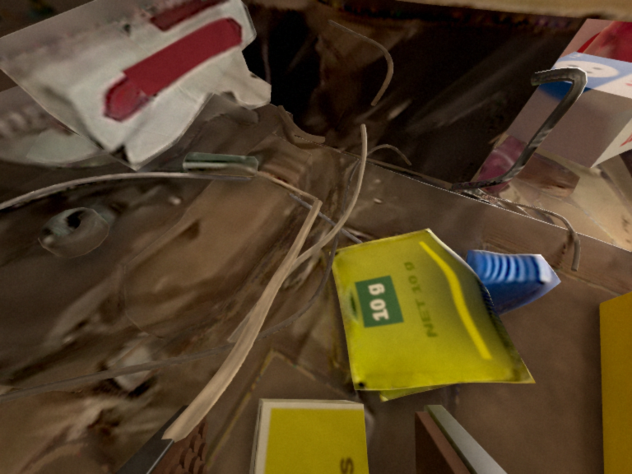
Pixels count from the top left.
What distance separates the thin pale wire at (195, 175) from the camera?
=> Estimated at 4.5 inches.
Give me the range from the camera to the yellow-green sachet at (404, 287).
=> Looks like 3.8 inches.
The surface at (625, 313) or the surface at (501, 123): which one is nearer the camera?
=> the surface at (625, 313)
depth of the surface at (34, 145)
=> 4.2 inches or so.
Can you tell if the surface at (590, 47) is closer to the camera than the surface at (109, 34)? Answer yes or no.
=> No.
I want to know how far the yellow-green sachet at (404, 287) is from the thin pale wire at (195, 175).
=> The distance is about 4.1 inches.
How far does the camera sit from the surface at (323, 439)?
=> About 2.9 inches.
